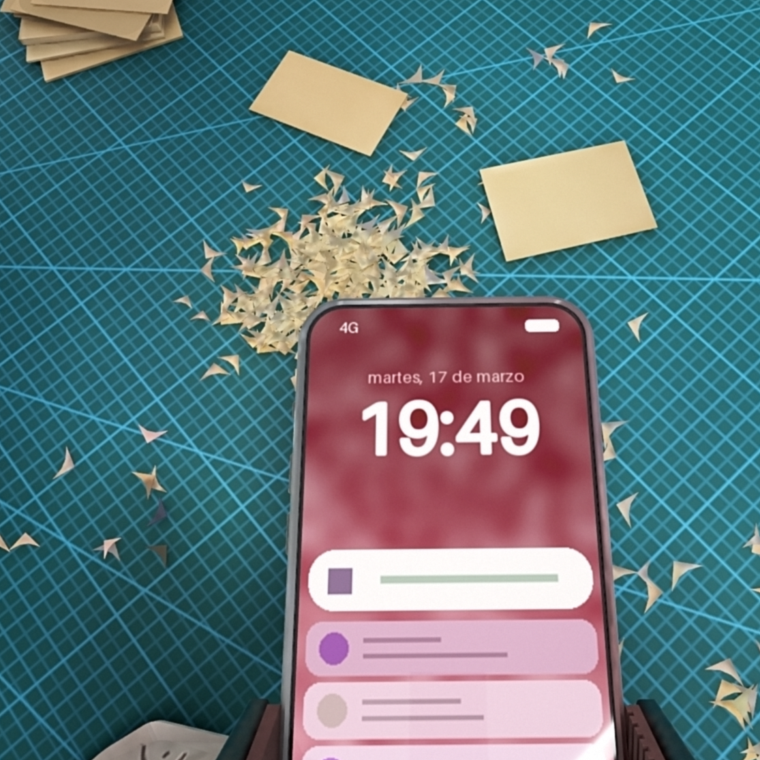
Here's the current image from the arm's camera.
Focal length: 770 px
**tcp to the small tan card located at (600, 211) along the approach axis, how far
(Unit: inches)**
Around 4.6 inches.

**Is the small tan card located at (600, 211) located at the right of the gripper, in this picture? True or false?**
True.

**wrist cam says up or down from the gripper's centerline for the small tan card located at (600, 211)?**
Up.

